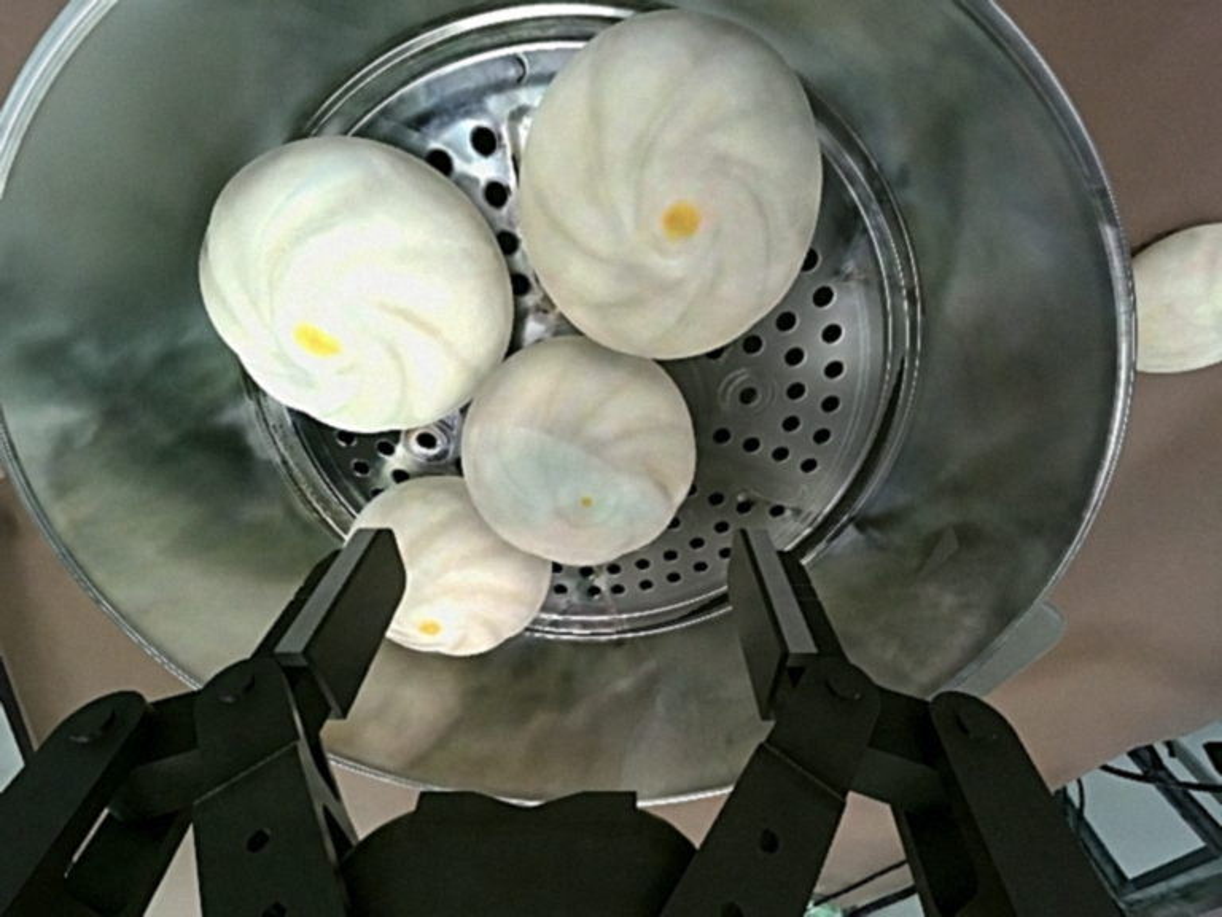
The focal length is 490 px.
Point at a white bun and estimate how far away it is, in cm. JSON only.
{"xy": [702, 210], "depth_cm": 10.5}
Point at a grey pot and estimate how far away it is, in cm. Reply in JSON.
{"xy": [860, 479], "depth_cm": 19.8}
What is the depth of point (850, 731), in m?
0.075
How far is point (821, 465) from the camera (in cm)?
19.8
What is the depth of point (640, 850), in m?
0.063
